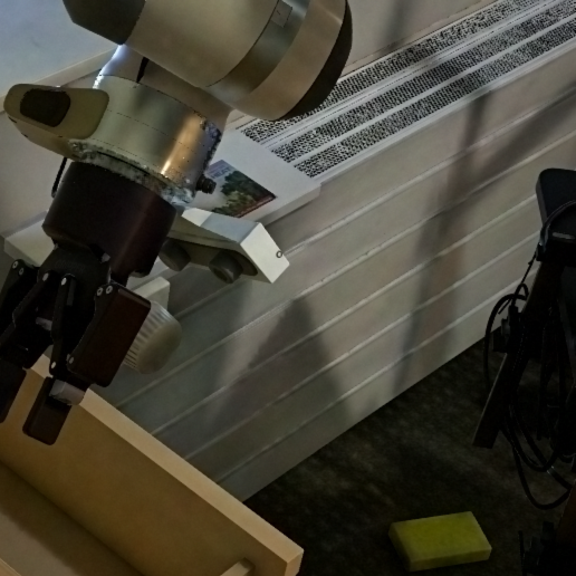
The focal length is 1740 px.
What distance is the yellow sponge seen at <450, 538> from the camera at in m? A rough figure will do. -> 2.2m
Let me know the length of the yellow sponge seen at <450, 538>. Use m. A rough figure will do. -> 0.1m
